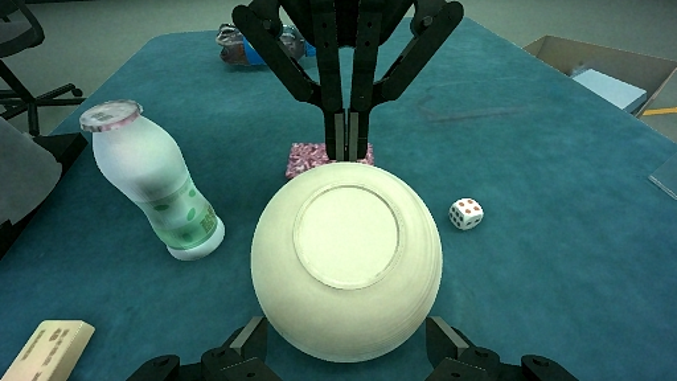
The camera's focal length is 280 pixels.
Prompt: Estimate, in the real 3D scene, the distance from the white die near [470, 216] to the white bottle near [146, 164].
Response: Roughly 8.2 in.

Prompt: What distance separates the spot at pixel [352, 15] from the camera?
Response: Roughly 5.8 in.

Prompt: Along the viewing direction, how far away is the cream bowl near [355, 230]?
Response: Roughly 4.9 in.

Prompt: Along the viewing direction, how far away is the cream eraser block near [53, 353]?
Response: Roughly 5.9 in.

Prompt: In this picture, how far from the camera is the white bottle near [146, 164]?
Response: Roughly 5.7 in.

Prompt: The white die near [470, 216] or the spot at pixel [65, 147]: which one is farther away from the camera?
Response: The spot at pixel [65, 147].

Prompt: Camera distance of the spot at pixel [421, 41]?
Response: Roughly 6.0 in.

